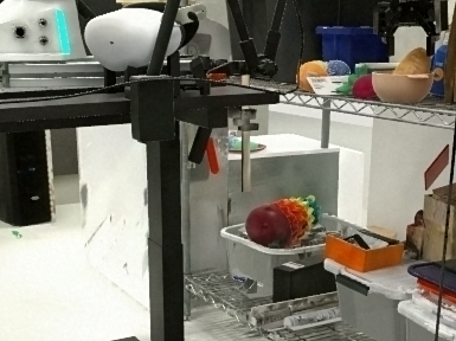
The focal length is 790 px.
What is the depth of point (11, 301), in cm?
264.1
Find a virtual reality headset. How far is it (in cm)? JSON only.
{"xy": [130, 30], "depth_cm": 126.6}
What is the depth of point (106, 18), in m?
1.300
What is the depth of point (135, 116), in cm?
126.5
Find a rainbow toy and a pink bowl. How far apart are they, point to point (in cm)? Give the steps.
Rainbow toy: at (281, 230), depth: about 217.8 cm
Pink bowl: at (418, 84), depth: about 152.5 cm
Gap in the image plane: about 31.0 cm
Depth gap = 217.8 - 152.5 = 65.3 cm
Straight-line distance = sqrt(gap in the image plane^2 + depth gap^2) = sqrt(31.0^2 + 65.3^2) = 72.3 cm
